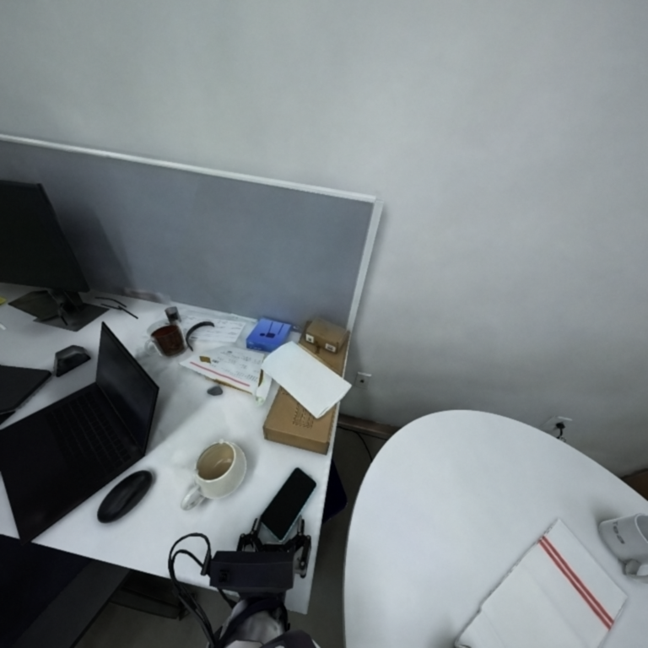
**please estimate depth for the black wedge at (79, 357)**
0.786 m

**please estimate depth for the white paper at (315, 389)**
0.701 m

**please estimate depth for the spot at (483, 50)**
0.476 m

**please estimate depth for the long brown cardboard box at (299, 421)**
0.648 m

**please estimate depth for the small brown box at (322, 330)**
0.852 m

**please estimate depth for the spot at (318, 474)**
0.629 m

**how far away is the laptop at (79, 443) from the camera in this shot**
0.618 m

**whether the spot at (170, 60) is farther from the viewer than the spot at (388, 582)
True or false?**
True

